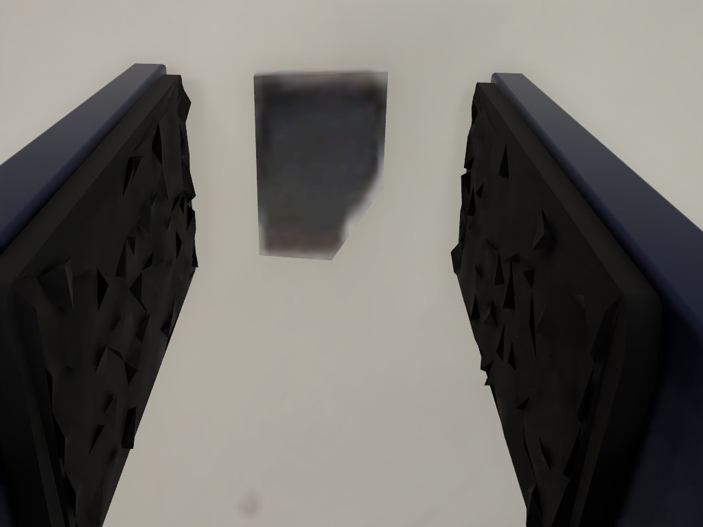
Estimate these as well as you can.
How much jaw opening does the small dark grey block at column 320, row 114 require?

roughly 16 millimetres

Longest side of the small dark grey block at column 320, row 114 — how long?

roughly 25 millimetres

